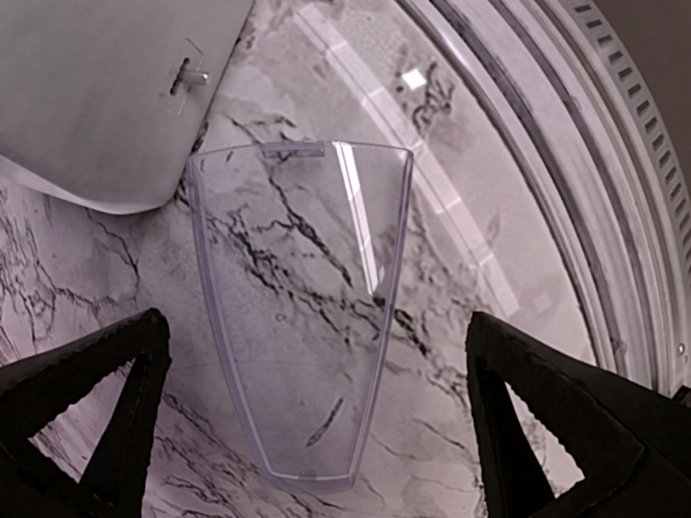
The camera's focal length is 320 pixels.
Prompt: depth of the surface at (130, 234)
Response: 4.4 inches

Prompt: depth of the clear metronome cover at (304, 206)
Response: 3.6 inches

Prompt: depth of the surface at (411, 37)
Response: 4.2 inches

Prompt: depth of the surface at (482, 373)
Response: 3.0 inches

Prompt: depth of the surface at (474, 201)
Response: 4.4 inches

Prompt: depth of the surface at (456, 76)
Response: 4.2 inches

